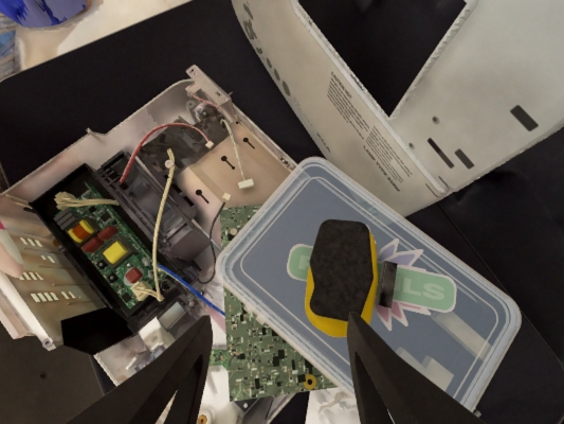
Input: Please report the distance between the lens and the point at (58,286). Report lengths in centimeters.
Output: 26.0 cm
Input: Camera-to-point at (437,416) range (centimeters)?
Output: 6.2 cm
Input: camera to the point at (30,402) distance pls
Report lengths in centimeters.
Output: 34.0 cm
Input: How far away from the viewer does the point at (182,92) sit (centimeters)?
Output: 32.9 cm
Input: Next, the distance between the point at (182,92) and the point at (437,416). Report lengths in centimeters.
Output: 35.4 cm
